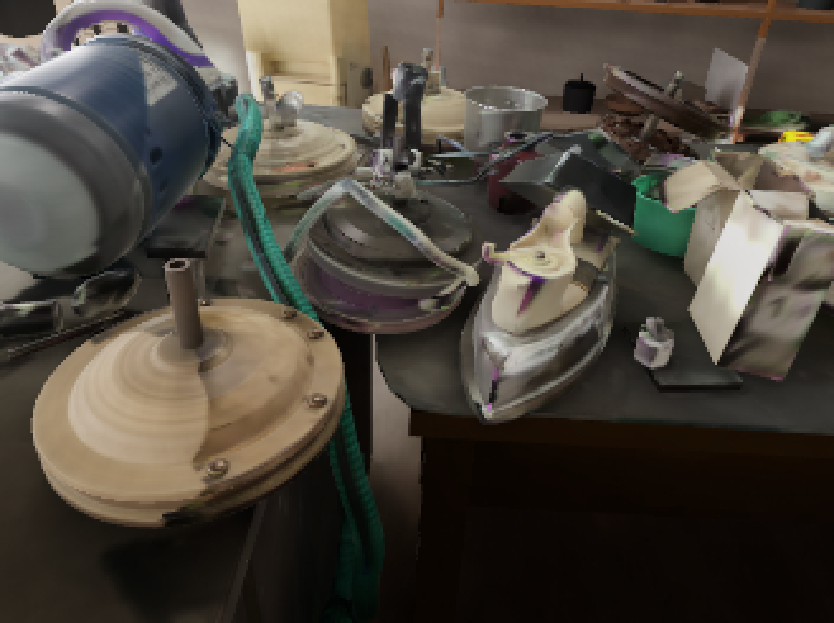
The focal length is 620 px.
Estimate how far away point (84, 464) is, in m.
0.336
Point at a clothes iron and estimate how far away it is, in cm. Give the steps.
Location: (518, 343)
Opposite edges: (515, 420), (570, 187)
Size in pixels = sqrt((570 - 515)**2 + (420 - 187)**2) = 239 px
Actual size ~ 19.2 cm
Depth = focal length * actual size / size in pixels = 620 * 19.2 / 239 = 49.8 cm
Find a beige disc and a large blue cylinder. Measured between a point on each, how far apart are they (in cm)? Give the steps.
Beige disc: at (229, 429), depth ~ 35.0 cm
Large blue cylinder: at (107, 219), depth ~ 45.6 cm
Difference across the image ~ 17.6 cm
Depth difference = 45.6 - 35.0 = 10.6 cm
Total distance = sqrt(difference across the image**2 + depth difference**2) = sqrt(17.6**2 + 10.6**2) = 20.5 cm
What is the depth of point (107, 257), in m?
0.480
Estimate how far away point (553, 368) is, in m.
0.474
